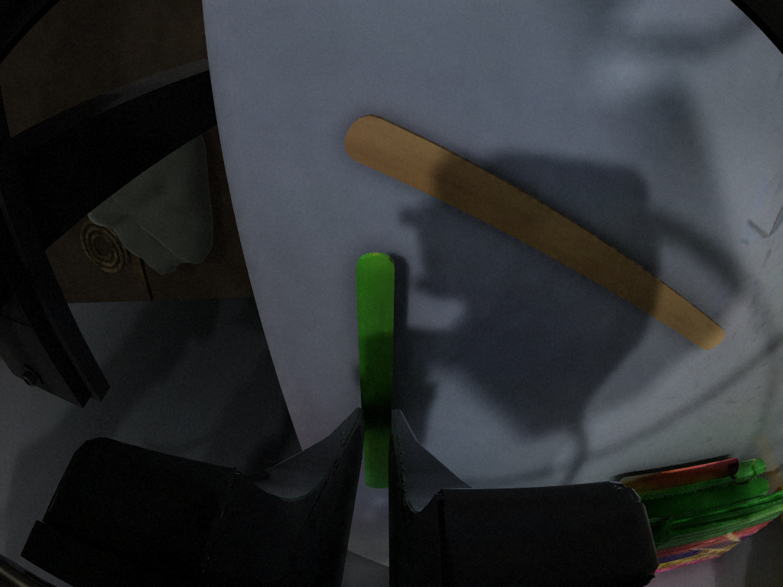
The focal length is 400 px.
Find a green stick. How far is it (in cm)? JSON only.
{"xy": [375, 417], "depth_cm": 14.0}
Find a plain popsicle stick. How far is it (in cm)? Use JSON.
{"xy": [579, 249], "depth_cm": 9.8}
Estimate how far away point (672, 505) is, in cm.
16.3
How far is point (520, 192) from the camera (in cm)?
9.1
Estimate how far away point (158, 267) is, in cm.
48.3
